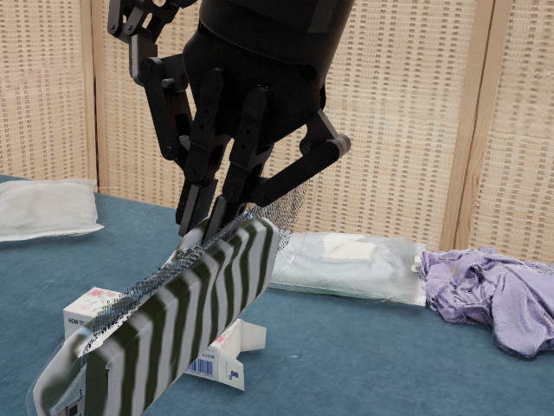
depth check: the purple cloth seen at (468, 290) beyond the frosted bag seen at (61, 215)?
no
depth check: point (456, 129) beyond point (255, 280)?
yes
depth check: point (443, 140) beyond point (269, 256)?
yes
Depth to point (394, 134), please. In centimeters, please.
121.2 cm
